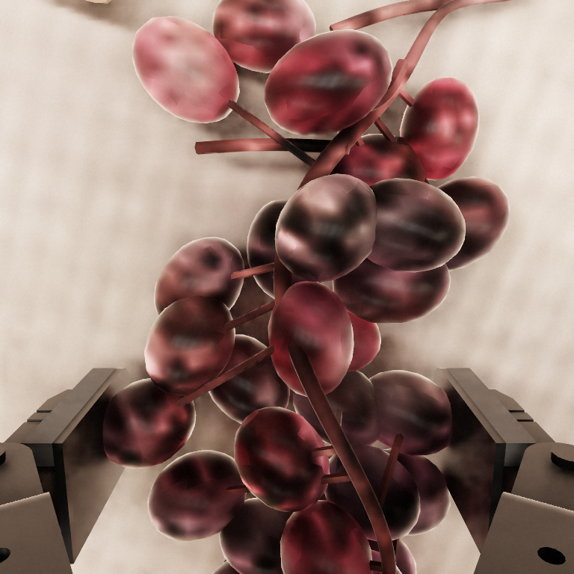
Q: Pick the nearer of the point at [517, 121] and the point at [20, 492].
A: the point at [20, 492]
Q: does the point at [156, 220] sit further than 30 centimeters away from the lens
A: no
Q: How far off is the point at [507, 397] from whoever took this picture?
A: 11.4 centimeters
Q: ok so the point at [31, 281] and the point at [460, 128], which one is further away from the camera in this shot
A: the point at [31, 281]
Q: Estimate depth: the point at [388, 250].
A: 9.0 centimeters
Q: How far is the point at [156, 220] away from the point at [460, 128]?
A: 6.8 centimeters
